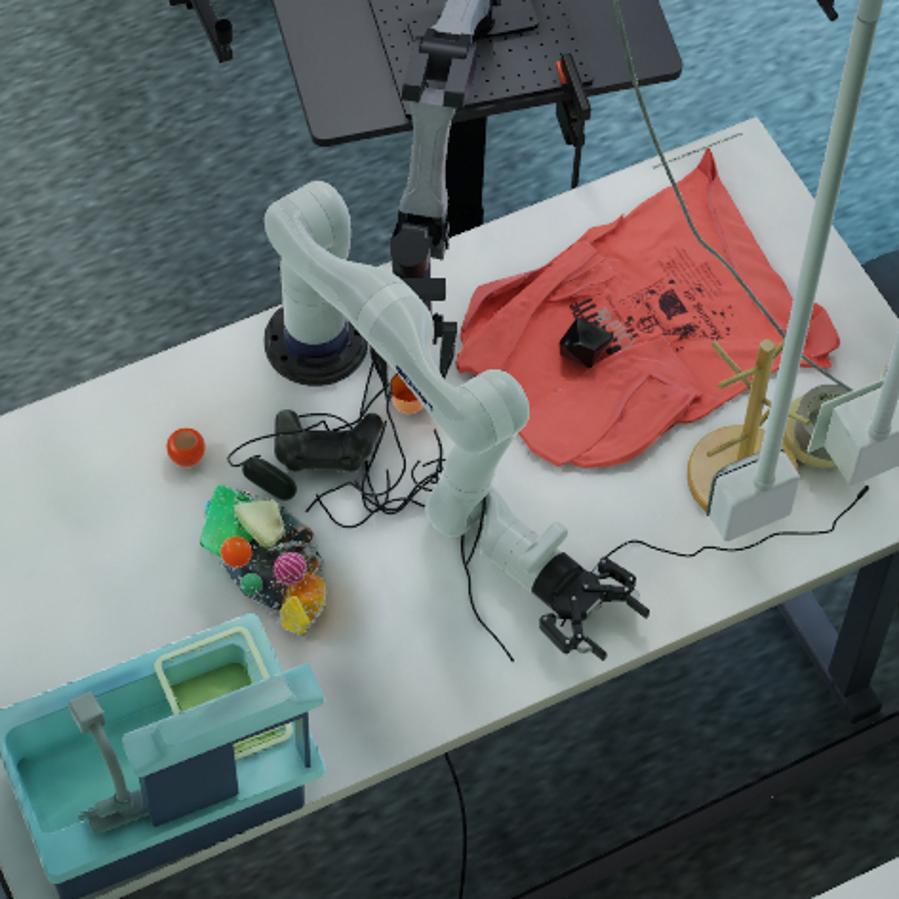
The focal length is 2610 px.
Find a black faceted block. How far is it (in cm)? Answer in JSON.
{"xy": [591, 336], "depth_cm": 389.0}
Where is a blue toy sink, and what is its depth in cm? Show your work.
Position in the image: (130, 810)
Opposite edges: (134, 657), (208, 845)
Apparent size = √((208 - 134)² + (845 - 657)²) = 202 px
Real size ≈ 27.4 cm
Depth = focal length × real size / apparent size = 2610 × 27.4 / 202 = 354.0 cm
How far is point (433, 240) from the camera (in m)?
3.864
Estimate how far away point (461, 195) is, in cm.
434.3
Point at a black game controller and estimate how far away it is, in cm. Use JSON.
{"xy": [292, 448], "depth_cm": 378.8}
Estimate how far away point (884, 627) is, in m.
4.291
